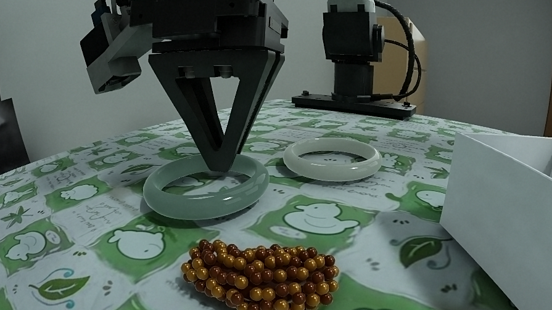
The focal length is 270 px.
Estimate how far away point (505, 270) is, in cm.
7.0
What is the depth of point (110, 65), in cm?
13.4
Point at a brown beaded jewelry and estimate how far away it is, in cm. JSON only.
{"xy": [231, 278], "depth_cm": 6.9}
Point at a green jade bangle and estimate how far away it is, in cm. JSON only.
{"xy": [261, 183], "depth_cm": 13.1}
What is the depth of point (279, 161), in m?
0.197
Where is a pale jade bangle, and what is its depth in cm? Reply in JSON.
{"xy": [366, 151], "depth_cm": 19.5}
